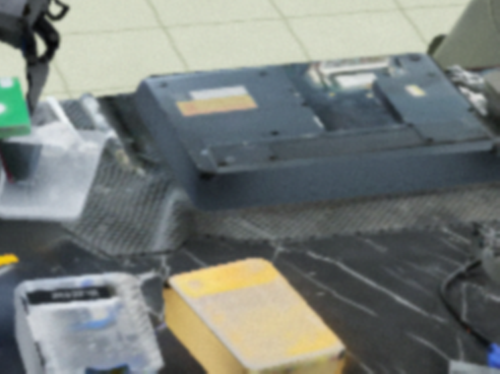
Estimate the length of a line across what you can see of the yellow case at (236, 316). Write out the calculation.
Actual span ≈ 13.1 cm
Edge pixels: (165, 316), (316, 316)
Span in the image = 316 − 165 = 151 px
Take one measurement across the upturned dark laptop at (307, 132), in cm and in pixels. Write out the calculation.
Actual span ≈ 30.4 cm
Edge pixels: (158, 145), (483, 117)
Span in the image = √((483 − 158)² + (145 − 117)²) = 326 px
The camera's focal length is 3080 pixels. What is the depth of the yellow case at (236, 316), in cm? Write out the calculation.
Depth = focal length × actual span / span in the image = 3080 × 13.1 / 151 = 267.2 cm
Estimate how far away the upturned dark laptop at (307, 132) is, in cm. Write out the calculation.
Depth = focal length × actual span / span in the image = 3080 × 30.4 / 326 = 287.2 cm
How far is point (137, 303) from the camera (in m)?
2.55
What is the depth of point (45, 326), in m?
2.52
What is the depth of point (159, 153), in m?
2.88
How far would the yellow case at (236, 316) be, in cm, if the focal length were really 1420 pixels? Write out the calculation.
Depth = focal length × actual span / span in the image = 1420 × 13.1 / 151 = 123.2 cm
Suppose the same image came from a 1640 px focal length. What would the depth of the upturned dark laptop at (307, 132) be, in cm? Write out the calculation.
Depth = focal length × actual span / span in the image = 1640 × 30.4 / 326 = 152.9 cm
